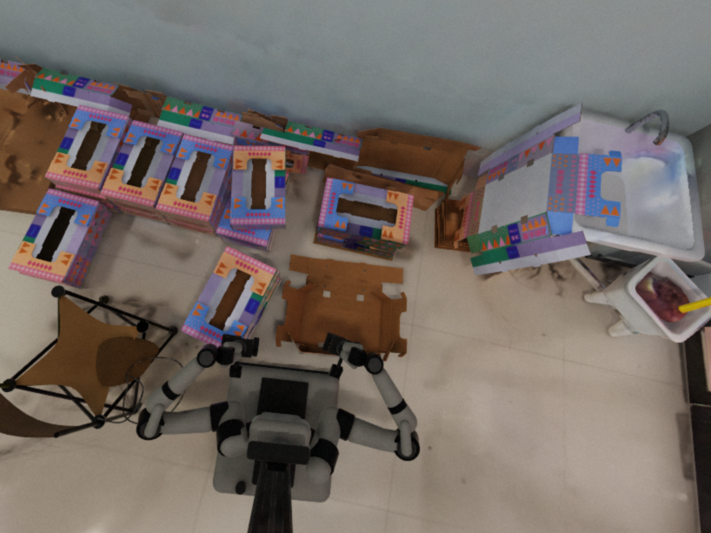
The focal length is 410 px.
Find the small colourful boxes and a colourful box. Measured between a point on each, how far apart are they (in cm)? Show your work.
Small colourful boxes: at (75, 223), depth ~ 188.2 cm
Colourful box: at (255, 202), depth ~ 198.7 cm
Gap in the image plane ~ 82.1 cm
Depth gap = 198.7 - 188.2 = 10.5 cm
Distance = sqrt(gap in the image plane**2 + depth gap**2) = sqrt(82.1**2 + 10.5**2) = 82.8 cm
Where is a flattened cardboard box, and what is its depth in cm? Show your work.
Location: (302, 312)
Opposite edges: (286, 303), (400, 316)
Span in pixels = sqrt((400 - 286)**2 + (316 - 303)**2) = 115 px
Actual span ~ 54.2 cm
Depth = focal length * actual span / span in pixels = 410 * 54.2 / 115 = 193.2 cm
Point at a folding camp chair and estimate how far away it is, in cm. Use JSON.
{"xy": [75, 362], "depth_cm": 159.5}
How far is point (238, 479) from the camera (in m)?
1.61
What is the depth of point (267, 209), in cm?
189.4
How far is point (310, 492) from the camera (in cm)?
161.6
